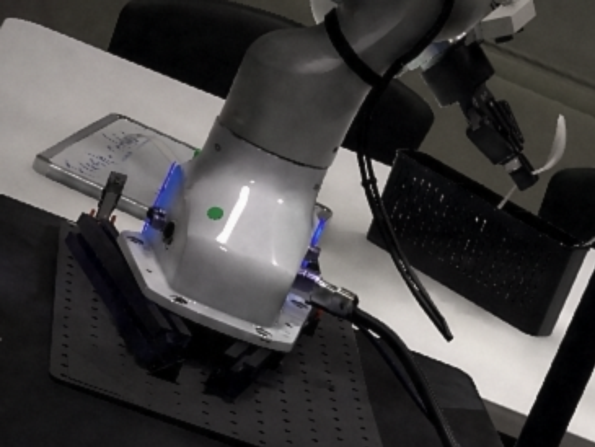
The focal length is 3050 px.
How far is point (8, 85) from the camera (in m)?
3.523
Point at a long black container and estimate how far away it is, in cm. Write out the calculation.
Position in the image: (537, 300)
Edges: (384, 187), (568, 296)
Span in pixels = √((568 - 384)² + (296 - 187)²) = 214 px
Physical span ≈ 25.9 cm
Distance from the camera = focal length × physical span / span in pixels = 3050 × 25.9 / 214 = 369.1 cm
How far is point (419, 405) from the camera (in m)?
2.769
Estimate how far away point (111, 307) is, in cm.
268.5
